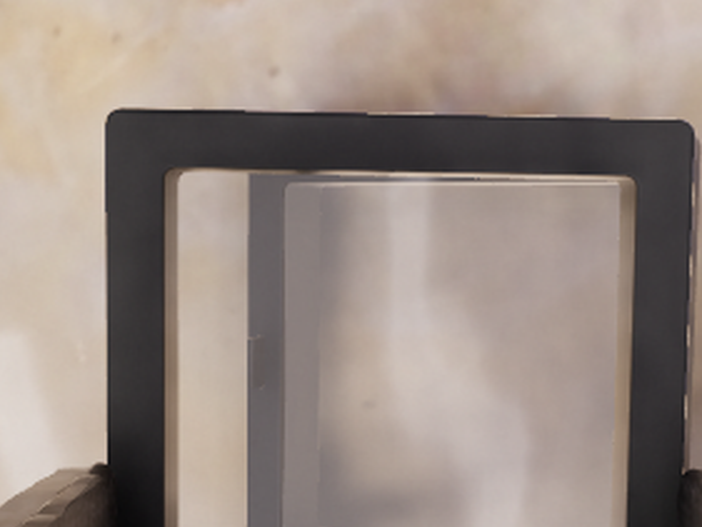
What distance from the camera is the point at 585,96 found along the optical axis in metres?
0.191

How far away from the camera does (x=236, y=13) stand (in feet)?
0.678

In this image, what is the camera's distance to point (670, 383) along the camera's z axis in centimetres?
14.5

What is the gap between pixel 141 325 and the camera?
0.146 m

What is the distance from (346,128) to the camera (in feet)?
0.476

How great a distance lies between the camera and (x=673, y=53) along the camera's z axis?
0.188 meters

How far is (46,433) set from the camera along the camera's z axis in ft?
0.711

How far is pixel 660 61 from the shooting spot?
188mm

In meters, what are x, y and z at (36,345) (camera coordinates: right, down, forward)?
(-0.055, 0.015, 0.217)

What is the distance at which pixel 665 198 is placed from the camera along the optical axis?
0.473 ft

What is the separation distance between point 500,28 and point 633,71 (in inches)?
0.87

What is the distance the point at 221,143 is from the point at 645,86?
0.076m

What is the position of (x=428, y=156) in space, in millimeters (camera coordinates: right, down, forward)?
(9, -13, 145)

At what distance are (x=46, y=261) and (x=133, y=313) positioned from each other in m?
0.075

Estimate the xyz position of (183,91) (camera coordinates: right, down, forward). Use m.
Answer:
(-0.028, -0.029, 0.209)
